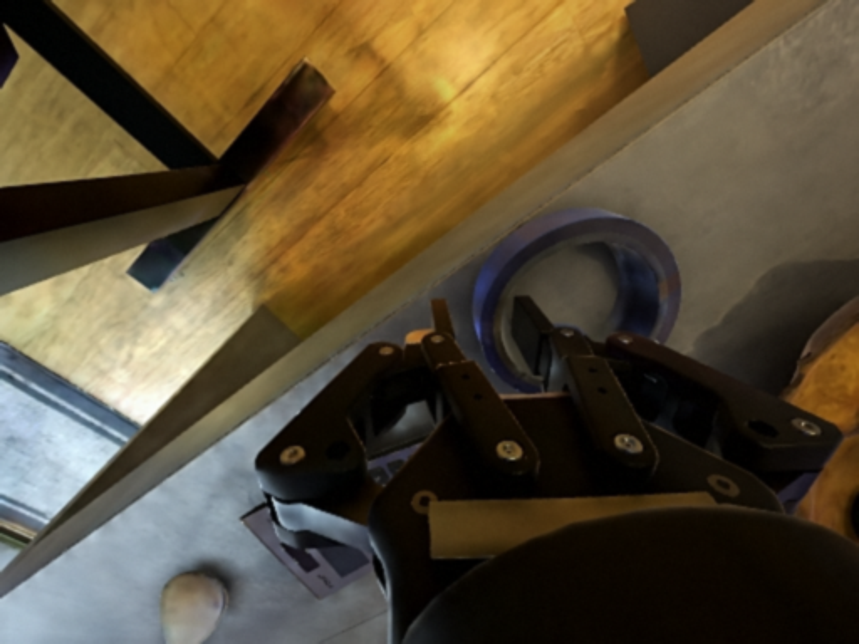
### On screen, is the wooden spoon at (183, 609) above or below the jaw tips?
The wooden spoon at (183, 609) appears below the jaw tips in the picture.

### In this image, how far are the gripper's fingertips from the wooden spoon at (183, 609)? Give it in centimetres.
It measures 35.0 cm.

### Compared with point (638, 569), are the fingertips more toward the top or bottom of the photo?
The fingertips are closer to the top edge than point (638, 569).

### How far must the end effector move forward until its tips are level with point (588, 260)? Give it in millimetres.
17 mm or so.

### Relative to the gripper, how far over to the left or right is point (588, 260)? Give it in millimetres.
Roughly 58 mm to the right.

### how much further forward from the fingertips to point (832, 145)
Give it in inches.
Around 0.7 in forward.

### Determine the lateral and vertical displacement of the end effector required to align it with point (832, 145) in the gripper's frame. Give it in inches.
Go 6.4 in to the right and 2.9 in up.

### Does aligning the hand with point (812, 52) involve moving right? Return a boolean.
True

